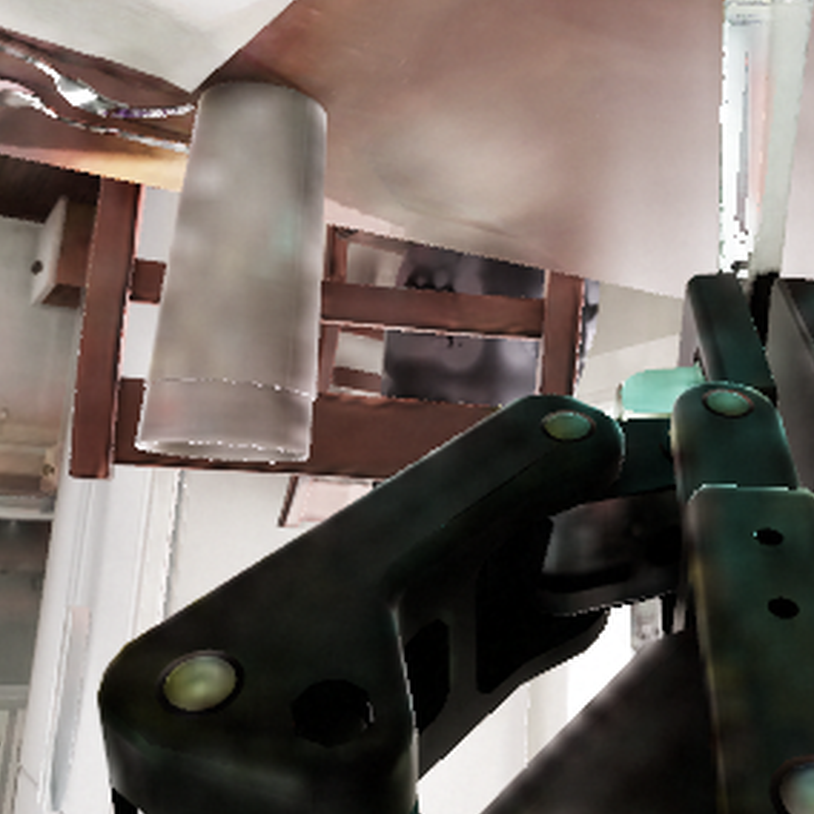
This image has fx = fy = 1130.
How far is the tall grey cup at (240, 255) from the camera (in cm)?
62.2
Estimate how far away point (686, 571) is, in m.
0.103
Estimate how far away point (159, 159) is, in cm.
74.2
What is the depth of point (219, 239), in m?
0.586
